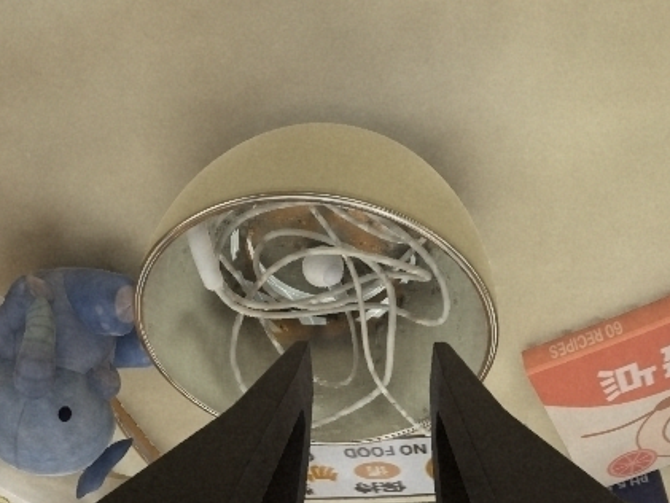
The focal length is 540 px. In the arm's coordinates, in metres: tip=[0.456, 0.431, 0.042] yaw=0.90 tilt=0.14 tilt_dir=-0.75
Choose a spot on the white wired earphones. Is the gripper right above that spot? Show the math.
White wired earphones: pixel (201, 244)
Where the gripper would land: (378, 178)
Gap right in the picture ≈ -0.050 m
Gap up in the picture ≈ 0.000 m
Picture right, in the arm's axes = (cos(yaw), sin(yaw)) = (cos(0.90), sin(0.90)) = (0.622, 0.783)
Picture up, in the arm's axes = (-sin(yaw), cos(yaw)) = (-0.783, 0.622)
Move = gap right × picture right + gap up × picture up = -0.050 × (0.622, 0.783) + 0.000 × (-0.783, 0.622) = (-0.031, -0.039) m
Goal = tip + move = (0.456, 0.431) + (-0.031, -0.039) = (0.425, 0.392) m
Distance to move = √((-0.031)² + (-0.039)²) = 0.050 m
Lined up (within 0.02 m)? 0.050 ≥ 0.02, so no
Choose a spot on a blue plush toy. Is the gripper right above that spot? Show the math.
Blue plush toy: pixel (56, 393)
Where the gripper would land: (378, 178)
Gap right in the picture ≈ -0.124 m
Gap up in the picture ≈ -0.063 m
Picture right, in the arm's axes = (cos(yaw), sin(yaw)) = (cos(0.90), sin(0.90)) = (0.622, 0.783)
Picture up, in the arm's axes = (-sin(yaw), cos(yaw)) = (-0.783, 0.622)
Move = gap right × picture right + gap up × picture up = -0.124 × (0.622, 0.783) + (-0.063) × (-0.783, 0.622) = (-0.028, -0.136) m
Goal = tip + move = (0.456, 0.431) + (-0.028, -0.136) = (0.428, 0.295) m
Distance to move = √((-0.028)² + (-0.136)²) = 0.139 m
Lined up (within 0.02 m)? 0.139 ≥ 0.02, so no
